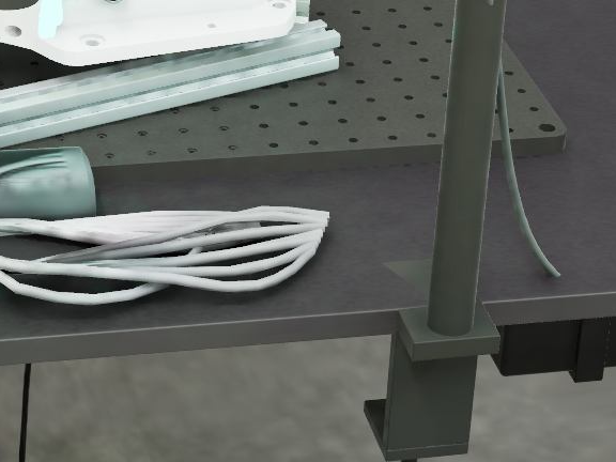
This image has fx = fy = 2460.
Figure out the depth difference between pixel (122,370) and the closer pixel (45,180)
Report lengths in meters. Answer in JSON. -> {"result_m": 1.61}
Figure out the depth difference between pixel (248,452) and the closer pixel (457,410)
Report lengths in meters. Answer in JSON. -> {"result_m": 1.47}
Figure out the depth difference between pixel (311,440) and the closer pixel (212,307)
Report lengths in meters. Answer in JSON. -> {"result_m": 1.56}
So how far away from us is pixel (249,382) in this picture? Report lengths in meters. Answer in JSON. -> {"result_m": 3.02}
